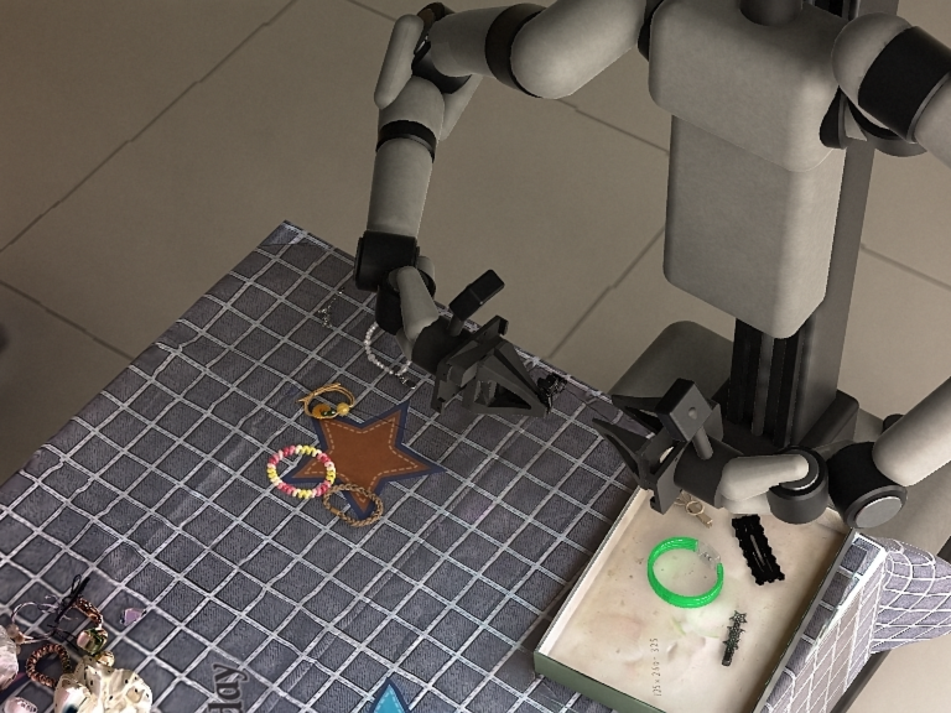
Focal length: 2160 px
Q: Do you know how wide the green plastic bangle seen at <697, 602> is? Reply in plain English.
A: 0.07 m, roughly.
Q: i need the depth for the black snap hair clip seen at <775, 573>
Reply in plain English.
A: I'd say 2.14 m.
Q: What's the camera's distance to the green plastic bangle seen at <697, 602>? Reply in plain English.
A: Depth: 2.12 m.
